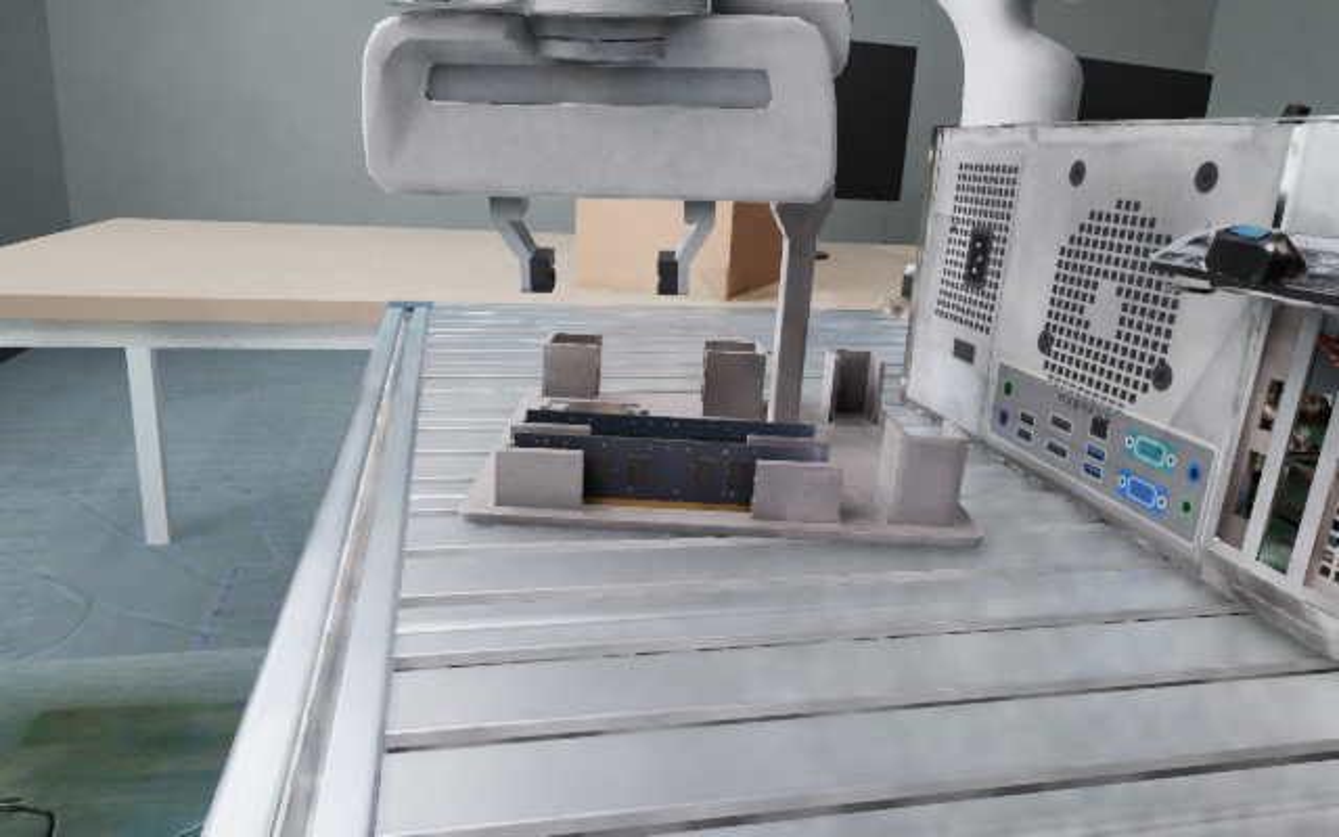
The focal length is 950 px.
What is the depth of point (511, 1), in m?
0.357
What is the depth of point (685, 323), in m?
0.864
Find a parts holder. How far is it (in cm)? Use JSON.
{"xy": [898, 503], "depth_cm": 39.8}
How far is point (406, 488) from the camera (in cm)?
42.6
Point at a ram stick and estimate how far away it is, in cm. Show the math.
Pixel: (714, 469)
Opposite edges: (669, 508), (672, 439)
Apparent span = √((672 - 669)² + (508 - 439)²) = 69 px
True span ≈ 3.0 cm
Depth = focal length × true span / apparent span = 950 × 3.0 / 69 = 41.3 cm
